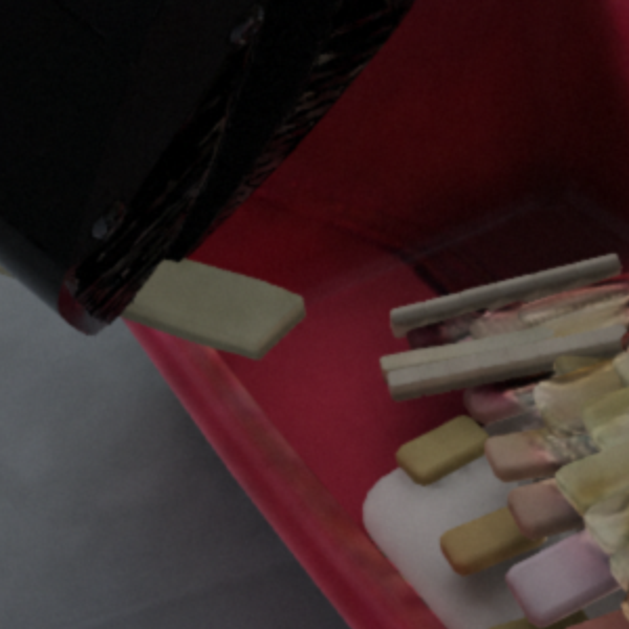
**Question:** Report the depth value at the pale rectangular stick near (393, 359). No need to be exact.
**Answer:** roughly 31 cm

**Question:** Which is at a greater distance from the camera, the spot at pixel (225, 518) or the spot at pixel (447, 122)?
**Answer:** the spot at pixel (447, 122)

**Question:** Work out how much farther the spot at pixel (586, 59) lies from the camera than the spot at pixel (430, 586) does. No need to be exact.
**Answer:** roughly 7 cm

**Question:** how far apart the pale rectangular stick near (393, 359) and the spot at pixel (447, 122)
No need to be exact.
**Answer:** roughly 7 cm

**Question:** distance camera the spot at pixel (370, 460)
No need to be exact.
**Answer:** roughly 31 cm

